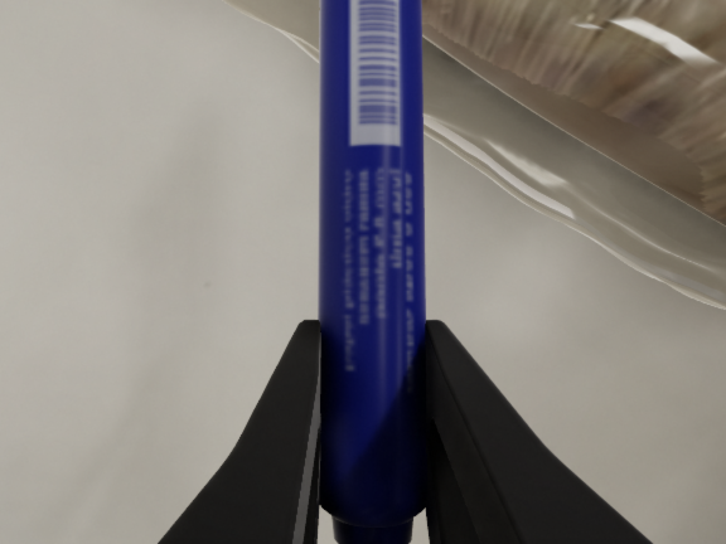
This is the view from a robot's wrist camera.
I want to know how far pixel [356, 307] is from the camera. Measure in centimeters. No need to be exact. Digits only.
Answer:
8
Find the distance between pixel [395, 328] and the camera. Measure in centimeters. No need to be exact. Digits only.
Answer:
8
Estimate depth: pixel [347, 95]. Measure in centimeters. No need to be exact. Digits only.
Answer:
9
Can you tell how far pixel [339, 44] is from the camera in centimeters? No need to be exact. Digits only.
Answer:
9
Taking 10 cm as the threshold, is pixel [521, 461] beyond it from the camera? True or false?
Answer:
False
